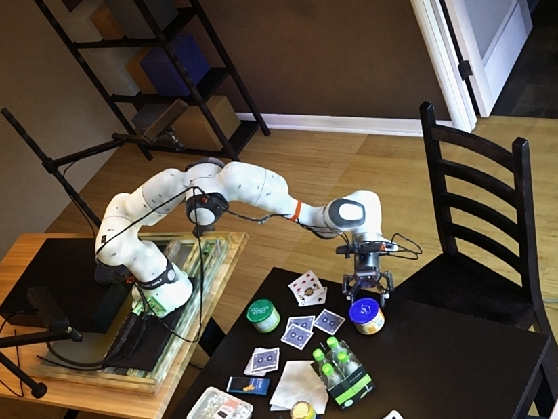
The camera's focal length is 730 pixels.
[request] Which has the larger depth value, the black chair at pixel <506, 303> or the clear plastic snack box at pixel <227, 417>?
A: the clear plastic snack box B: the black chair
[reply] B
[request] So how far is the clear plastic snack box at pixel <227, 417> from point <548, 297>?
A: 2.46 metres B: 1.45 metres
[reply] B
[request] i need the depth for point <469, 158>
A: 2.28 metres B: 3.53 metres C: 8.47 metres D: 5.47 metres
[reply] B
